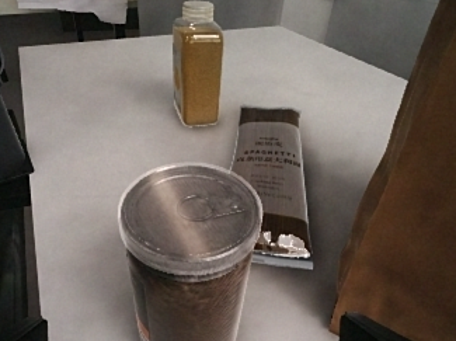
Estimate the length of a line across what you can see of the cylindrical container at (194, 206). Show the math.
True span ≈ 6.3 cm
Opposite edges: (129, 268), (249, 268)
Span in pixels = 249 − 129 = 120 px
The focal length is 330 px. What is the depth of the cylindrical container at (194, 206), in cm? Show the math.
Distance = focal length × true span ÷ span in pixels = 330 × 6.3 ÷ 120 = 17.3 cm
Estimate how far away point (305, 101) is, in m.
0.573
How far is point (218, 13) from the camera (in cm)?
93.2
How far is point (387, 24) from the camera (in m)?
0.927
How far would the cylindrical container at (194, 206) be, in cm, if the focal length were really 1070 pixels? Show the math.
Distance = focal length × true span ÷ span in pixels = 1070 × 6.3 ÷ 120 = 56.2 cm
